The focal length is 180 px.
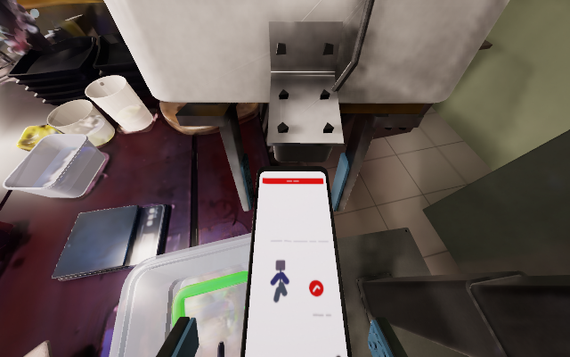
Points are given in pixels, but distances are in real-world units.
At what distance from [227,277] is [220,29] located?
26.9cm

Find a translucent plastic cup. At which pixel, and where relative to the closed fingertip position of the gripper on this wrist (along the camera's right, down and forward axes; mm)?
[59, 120], offset (-608, -242, 389)

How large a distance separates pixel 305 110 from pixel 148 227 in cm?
46.8

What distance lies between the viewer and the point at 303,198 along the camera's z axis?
17.4 cm

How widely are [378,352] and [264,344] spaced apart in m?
0.073

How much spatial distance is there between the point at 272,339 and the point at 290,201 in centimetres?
10.1

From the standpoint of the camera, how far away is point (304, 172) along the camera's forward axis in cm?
18.8

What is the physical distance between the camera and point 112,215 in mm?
397

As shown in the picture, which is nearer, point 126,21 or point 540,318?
point 126,21

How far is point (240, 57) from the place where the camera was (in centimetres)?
7.6

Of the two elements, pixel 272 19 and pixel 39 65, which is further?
pixel 39 65

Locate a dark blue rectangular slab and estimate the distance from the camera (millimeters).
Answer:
[103,249], 363 millimeters

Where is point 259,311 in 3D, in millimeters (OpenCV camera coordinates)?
(-18, 96, 130)

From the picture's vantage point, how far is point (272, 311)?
5.13 inches

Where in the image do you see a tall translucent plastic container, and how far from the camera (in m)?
(134, 120), 0.525 m

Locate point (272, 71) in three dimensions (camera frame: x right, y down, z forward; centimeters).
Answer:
(-0.5, -4.5, 7.6)

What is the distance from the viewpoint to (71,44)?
23.67 inches

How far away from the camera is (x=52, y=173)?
17.45 inches

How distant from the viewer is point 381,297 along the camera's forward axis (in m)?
0.689

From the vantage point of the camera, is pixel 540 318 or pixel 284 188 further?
pixel 540 318

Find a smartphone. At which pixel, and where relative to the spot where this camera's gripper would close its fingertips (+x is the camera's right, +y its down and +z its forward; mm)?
(300, 258), offset (14, -19, 48)
